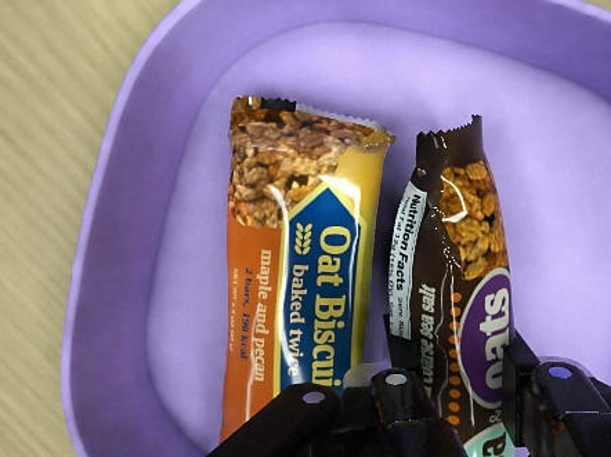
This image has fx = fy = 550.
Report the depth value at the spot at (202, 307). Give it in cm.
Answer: Close to 18 cm.
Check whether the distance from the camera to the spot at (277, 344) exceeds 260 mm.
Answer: No
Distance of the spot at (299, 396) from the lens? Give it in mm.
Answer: The spot at (299, 396) sits about 117 mm away.
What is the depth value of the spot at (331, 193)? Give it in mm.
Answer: Close to 146 mm.
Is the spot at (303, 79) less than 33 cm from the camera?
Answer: Yes
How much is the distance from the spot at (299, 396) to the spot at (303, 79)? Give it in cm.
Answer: I get 9 cm.
